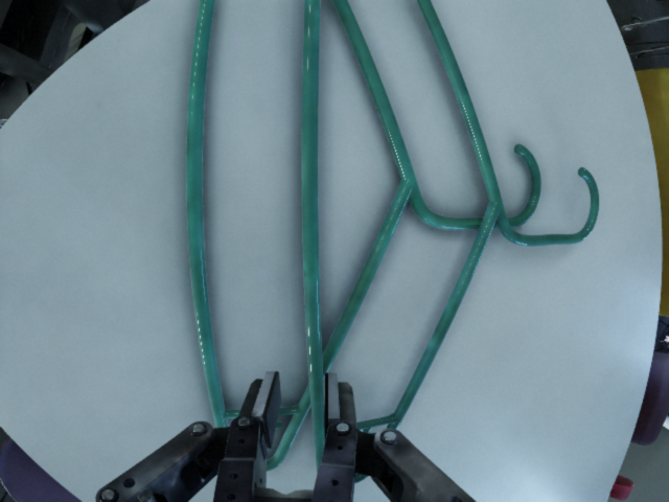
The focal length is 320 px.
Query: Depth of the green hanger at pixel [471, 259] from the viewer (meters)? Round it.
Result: 0.19 m
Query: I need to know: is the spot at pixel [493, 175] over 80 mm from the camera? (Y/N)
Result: Y
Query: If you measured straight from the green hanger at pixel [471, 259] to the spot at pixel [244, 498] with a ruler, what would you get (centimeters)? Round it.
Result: 17 cm
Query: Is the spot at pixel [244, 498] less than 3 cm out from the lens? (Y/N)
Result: N
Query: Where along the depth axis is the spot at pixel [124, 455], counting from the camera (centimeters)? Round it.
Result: 18 cm
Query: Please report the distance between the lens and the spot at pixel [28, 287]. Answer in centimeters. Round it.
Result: 14 cm
